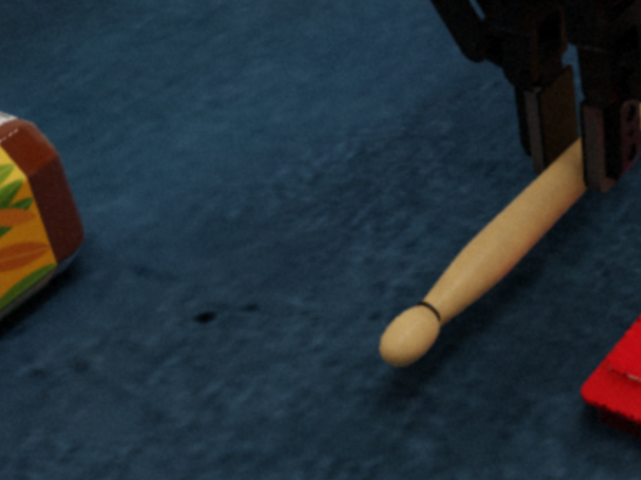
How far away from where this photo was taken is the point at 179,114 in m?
0.60

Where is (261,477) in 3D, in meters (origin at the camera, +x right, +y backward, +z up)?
(-0.018, -0.414, -0.072)

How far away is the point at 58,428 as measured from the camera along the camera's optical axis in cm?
44.7

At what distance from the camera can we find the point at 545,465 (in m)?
0.40

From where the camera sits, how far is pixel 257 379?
0.45m

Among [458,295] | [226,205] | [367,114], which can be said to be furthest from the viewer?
[367,114]

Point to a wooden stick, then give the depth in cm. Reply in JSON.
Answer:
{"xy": [538, 199], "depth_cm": 44.8}

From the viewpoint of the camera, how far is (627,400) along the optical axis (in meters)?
0.39

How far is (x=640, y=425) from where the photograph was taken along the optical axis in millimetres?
392

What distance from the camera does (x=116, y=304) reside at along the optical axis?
495 mm

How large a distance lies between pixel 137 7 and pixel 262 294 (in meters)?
0.26

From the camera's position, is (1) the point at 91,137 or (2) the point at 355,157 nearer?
(2) the point at 355,157

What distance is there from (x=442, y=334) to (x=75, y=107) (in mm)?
246

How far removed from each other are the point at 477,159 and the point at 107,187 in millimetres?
154

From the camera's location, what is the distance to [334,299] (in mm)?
476

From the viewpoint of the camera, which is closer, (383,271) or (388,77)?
(383,271)

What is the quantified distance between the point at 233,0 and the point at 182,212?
186mm

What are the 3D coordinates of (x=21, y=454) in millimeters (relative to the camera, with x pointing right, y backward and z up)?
(-95, -440, -68)
